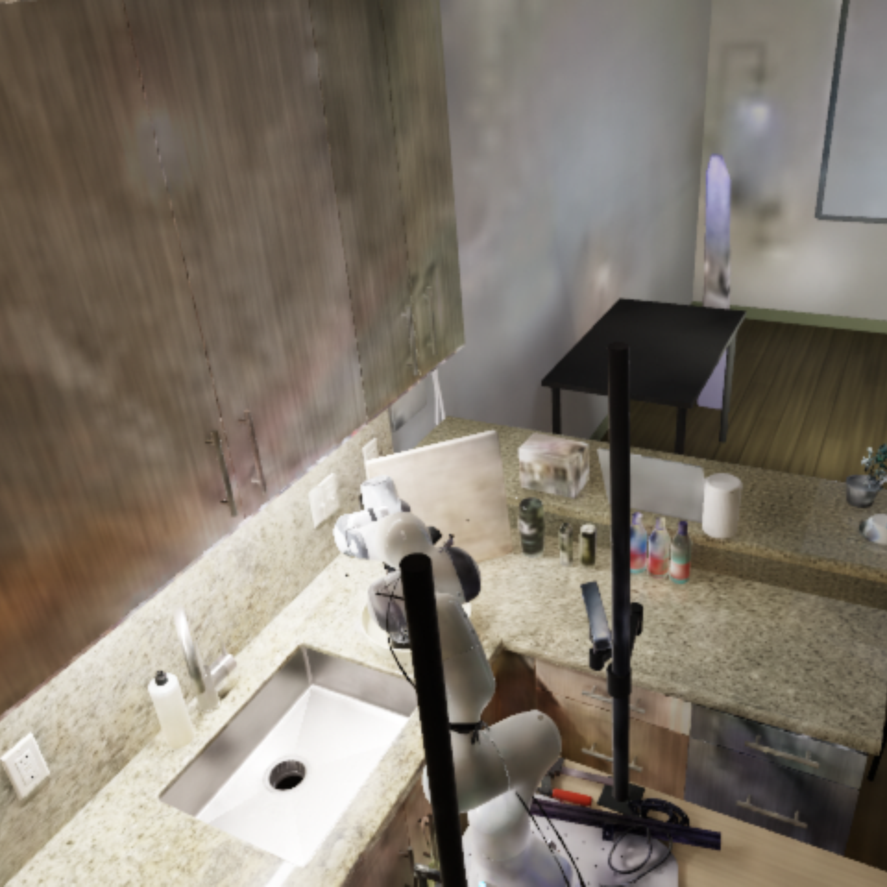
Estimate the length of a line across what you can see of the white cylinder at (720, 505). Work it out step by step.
Real size ≈ 17.3 cm
Endpoints: (717, 537), (725, 473)
Apparent size = √((725 - 717)² + (537 - 473)²) = 64 px
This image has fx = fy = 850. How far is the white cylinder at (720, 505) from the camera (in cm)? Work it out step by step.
Depth = focal length · real size / apparent size = 850 · 17.3 / 64 = 229.8 cm
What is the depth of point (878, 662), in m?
2.020
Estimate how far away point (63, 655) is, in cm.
132.6
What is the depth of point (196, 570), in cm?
199.3
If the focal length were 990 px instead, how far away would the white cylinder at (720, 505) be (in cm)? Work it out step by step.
Depth = focal length · real size / apparent size = 990 · 17.3 / 64 = 267.6 cm
